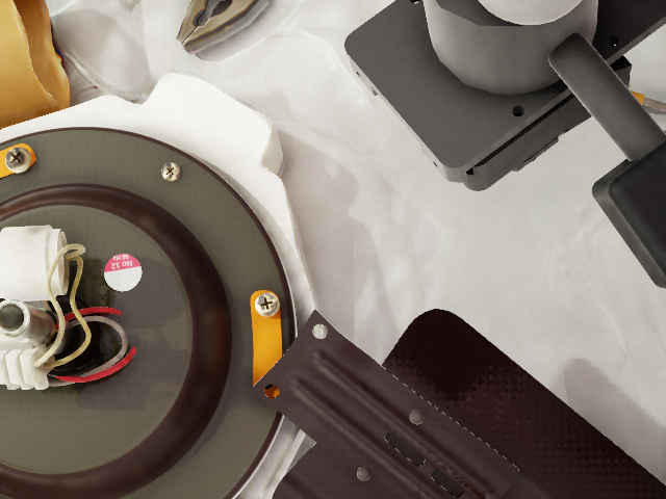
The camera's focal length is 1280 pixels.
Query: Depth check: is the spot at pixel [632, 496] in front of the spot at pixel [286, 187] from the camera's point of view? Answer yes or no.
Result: Yes
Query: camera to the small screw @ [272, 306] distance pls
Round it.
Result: About 53 centimetres from the camera.
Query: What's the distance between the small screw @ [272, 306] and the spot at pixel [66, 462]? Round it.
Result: 10 centimetres
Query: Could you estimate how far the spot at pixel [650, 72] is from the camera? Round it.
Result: It's roughly 61 centimetres from the lens.
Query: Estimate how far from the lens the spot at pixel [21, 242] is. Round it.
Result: 48 centimetres or so.
